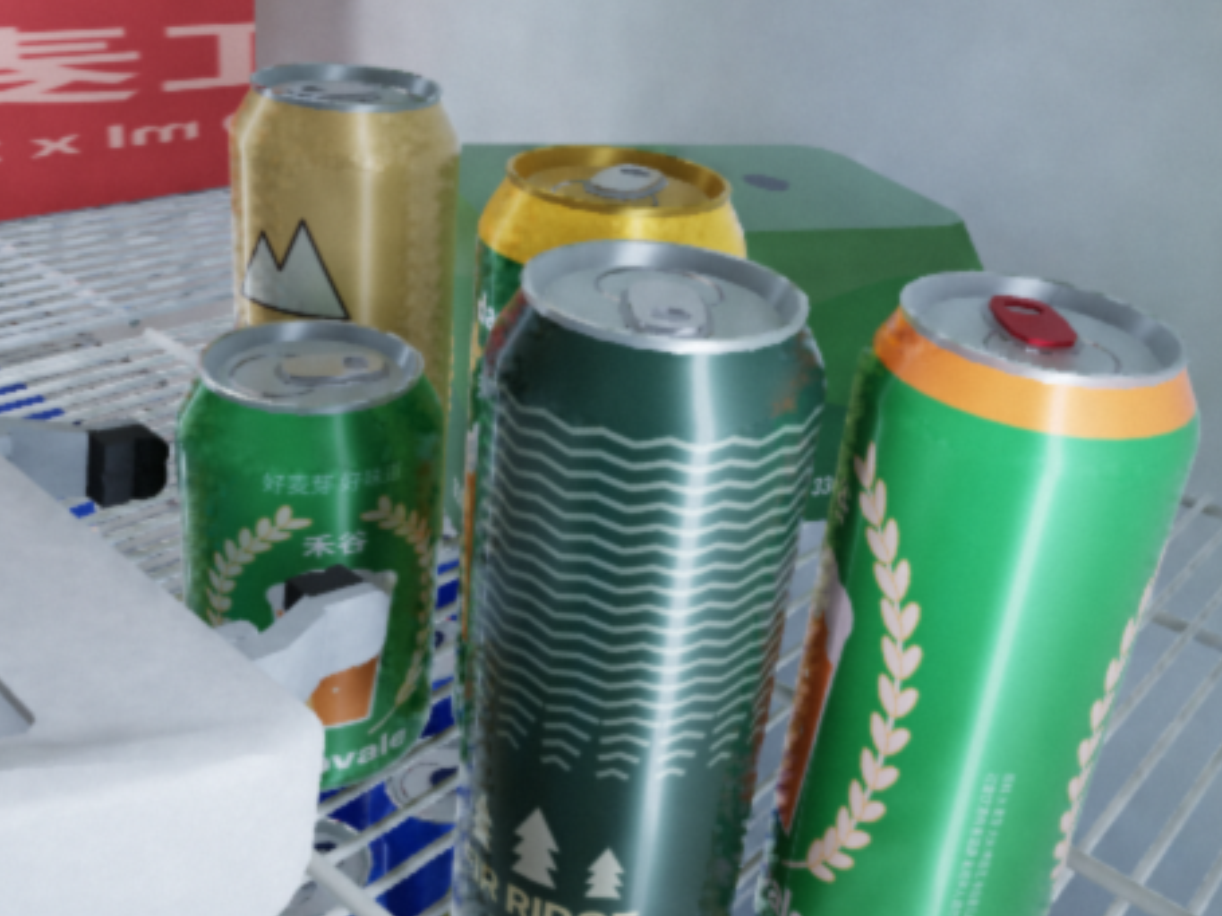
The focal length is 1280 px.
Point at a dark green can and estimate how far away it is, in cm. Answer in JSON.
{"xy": [707, 398], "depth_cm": 21.7}
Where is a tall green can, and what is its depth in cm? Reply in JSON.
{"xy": [1005, 436], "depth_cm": 22.2}
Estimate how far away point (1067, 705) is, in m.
0.244
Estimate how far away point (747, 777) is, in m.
0.267
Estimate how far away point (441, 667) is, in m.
0.624
